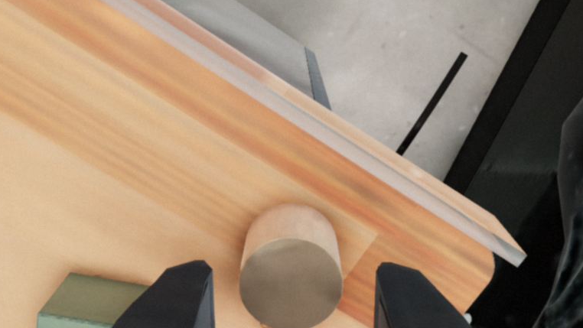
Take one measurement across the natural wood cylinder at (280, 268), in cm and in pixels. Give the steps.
True size ≈ 2.8 cm
Edges: (238, 275), (339, 259)
Apparent size = √((339 - 238)² + (275 - 259)²) = 102 px
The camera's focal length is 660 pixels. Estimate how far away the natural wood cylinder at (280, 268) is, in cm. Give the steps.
Distance = focal length · true size / apparent size = 660 · 2.8 / 102 = 18.1 cm
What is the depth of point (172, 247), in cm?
20.9
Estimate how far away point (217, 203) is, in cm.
20.4
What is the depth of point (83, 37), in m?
0.188
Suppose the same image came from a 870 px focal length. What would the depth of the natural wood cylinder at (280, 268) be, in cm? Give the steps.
Distance = focal length · true size / apparent size = 870 · 2.8 / 102 = 23.9 cm
